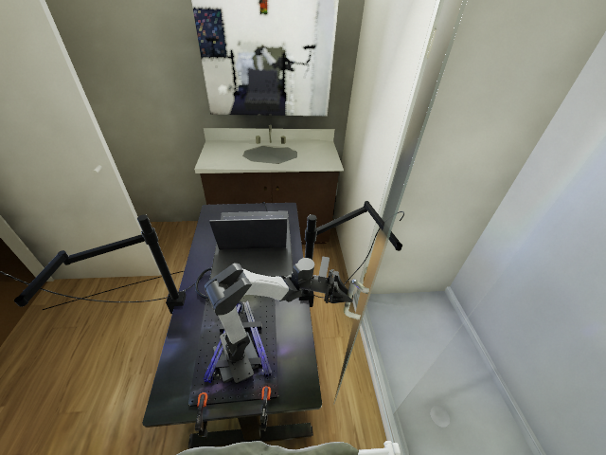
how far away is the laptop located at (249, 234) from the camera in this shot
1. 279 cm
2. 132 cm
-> 2
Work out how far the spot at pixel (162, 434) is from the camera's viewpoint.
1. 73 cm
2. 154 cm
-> 2
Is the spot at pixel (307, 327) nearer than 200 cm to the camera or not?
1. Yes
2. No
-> 1
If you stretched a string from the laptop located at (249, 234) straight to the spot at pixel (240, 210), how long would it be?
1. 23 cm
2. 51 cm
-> 2
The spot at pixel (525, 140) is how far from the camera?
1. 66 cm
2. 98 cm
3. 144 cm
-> 3
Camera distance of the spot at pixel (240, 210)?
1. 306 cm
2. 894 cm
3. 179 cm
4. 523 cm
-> 3
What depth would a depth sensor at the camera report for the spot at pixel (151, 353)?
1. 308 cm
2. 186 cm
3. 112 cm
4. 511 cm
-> 2
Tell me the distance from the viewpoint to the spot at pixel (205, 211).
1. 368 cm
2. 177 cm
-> 2
